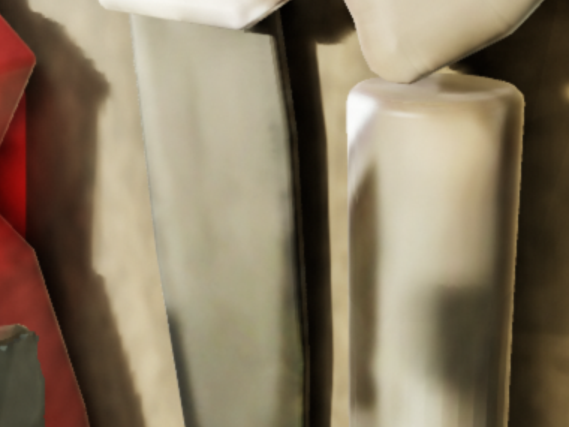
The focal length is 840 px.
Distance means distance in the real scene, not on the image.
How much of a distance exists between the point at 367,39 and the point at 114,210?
0.067m

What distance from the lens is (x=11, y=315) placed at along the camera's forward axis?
0.144 meters

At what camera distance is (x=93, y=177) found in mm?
147

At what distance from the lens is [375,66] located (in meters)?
0.100

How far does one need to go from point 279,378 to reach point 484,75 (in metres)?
0.061

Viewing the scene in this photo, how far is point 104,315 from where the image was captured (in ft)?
0.512

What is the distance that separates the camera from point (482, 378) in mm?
114

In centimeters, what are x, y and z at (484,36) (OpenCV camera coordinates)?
(2.3, -2.1, 9.5)

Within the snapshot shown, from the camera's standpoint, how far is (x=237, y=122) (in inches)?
5.08

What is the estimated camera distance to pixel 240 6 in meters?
0.113

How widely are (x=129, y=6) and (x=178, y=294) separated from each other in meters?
0.049

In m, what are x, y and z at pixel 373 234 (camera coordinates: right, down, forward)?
(0.012, 0.003, 0.110)

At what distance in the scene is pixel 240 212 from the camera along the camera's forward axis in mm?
134

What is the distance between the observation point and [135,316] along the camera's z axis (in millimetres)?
154

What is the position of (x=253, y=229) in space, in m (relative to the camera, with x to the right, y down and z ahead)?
(-0.005, 0.003, 0.135)

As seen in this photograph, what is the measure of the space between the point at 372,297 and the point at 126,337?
0.196 feet
